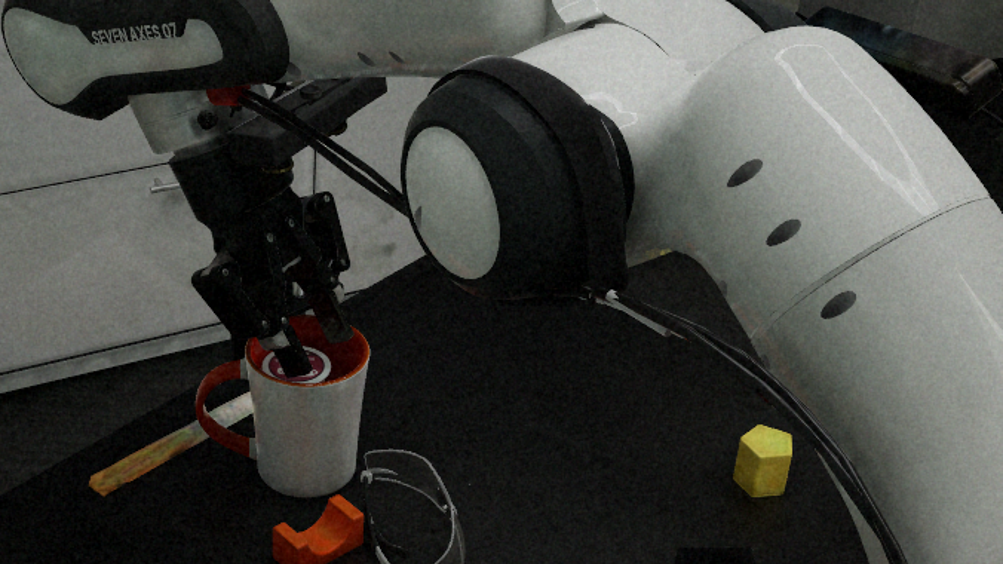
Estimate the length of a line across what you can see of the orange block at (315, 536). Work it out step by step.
Actual size ≈ 7.0 cm
Edge pixels: (274, 558), (362, 512)
Size in the image = √((362 - 274)² + (558 - 512)²) = 99 px
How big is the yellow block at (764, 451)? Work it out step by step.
Actual size ≈ 5.4 cm
Edge pixels: (756, 497), (769, 427)
Size in the image = √((769 - 756)² + (497 - 427)²) = 71 px
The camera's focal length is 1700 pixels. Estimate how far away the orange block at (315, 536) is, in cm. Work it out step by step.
Depth = focal length × actual size / size in the image = 1700 × 7.0 / 99 = 120.2 cm
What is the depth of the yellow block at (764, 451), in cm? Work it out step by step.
Depth = focal length × actual size / size in the image = 1700 × 5.4 / 71 = 129.3 cm
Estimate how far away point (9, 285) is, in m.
2.60
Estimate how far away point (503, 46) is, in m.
0.78
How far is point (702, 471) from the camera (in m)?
1.31
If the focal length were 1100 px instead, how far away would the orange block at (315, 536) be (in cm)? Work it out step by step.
Depth = focal length × actual size / size in the image = 1100 × 7.0 / 99 = 77.8 cm
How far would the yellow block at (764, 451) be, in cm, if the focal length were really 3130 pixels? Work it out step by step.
Depth = focal length × actual size / size in the image = 3130 × 5.4 / 71 = 238.1 cm
